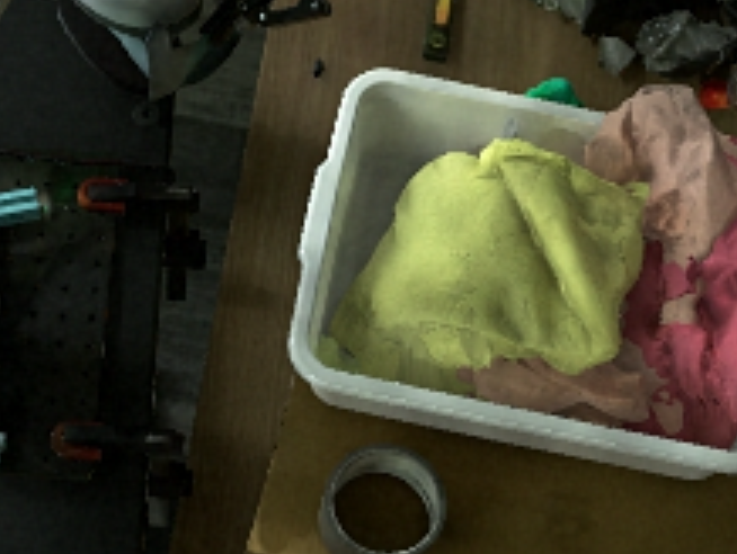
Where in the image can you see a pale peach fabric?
(667,130)

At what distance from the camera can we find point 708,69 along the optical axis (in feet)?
6.004

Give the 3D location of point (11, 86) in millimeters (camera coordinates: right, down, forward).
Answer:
(-328, -176, 1664)

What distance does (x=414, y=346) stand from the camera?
52.03 inches

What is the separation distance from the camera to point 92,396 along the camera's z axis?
153.2cm

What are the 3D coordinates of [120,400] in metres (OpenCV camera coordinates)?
(-0.212, 0.105, 1.546)

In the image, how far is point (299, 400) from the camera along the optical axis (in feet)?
4.509

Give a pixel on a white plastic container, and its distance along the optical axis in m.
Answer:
(407, 136), 1.442 m

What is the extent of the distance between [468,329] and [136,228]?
16.80 inches

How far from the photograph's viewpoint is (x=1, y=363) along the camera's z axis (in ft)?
5.039

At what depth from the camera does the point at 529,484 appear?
1364 millimetres

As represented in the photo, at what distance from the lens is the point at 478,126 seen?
1.415 meters

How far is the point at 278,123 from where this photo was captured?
1.774 m
